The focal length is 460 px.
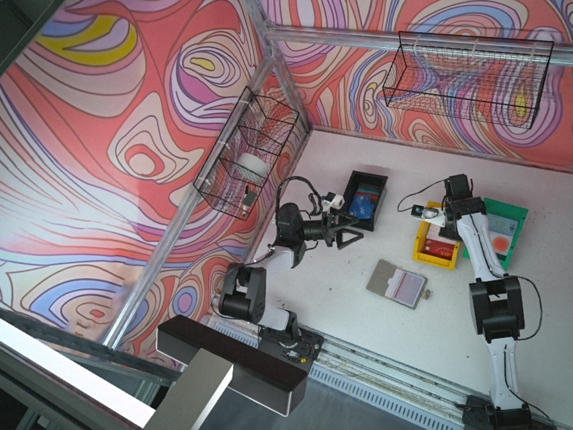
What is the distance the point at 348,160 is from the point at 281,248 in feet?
1.822

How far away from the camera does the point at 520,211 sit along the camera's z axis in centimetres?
128.2

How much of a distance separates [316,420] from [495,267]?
26.46 inches

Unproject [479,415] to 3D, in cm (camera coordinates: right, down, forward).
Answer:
(48.2, 49.9, 113.5)

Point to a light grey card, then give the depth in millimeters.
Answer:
(502, 228), 1330 millimeters

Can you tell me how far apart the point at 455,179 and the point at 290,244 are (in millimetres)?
456

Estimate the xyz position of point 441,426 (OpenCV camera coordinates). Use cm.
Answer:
(39.4, 54.1, 116.4)

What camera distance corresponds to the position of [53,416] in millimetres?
428

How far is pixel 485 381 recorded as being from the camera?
46.39 inches

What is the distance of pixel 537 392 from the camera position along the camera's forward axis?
113.3 centimetres

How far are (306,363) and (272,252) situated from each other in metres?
0.396

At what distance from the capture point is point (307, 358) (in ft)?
4.405

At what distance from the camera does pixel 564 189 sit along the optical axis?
4.416ft

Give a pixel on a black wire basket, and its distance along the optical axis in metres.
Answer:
(533,120), 1.042 metres

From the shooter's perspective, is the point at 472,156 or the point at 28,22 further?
the point at 28,22

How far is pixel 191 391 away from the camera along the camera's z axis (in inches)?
16.39

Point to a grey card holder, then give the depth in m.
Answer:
(409, 293), 1.325 m

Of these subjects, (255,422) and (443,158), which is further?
(443,158)

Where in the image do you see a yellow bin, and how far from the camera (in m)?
(424,227), 1.367 m

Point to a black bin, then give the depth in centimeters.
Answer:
(369,179), 149.8 centimeters

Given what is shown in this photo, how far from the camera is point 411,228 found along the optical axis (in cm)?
143.9

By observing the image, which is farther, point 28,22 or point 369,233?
point 28,22
